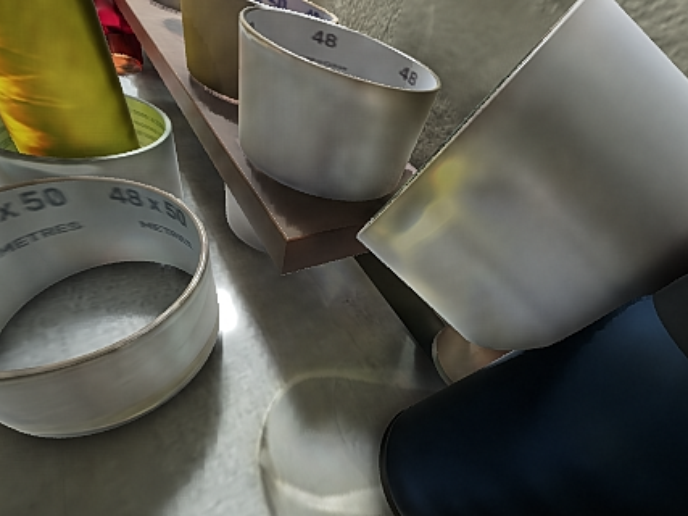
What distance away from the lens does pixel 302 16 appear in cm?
13.2

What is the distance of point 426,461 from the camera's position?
0.091m

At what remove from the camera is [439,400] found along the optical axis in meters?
0.098

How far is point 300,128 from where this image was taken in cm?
10.0

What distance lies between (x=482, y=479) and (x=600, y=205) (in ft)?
0.229

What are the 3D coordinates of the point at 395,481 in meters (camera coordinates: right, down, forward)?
(0.019, 0.083, 0.106)

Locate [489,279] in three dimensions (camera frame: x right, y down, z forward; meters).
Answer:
(0.032, 0.005, 0.061)

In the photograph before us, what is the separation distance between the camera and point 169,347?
0.317 feet

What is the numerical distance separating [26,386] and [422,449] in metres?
0.112

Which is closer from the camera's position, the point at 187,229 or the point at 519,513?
the point at 519,513

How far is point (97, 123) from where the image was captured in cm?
13.4

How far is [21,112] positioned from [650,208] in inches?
8.10

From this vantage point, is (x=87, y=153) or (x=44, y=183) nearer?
(x=44, y=183)

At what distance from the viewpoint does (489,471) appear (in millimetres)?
70

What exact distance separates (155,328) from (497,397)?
0.096 metres

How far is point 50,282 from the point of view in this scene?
134 millimetres
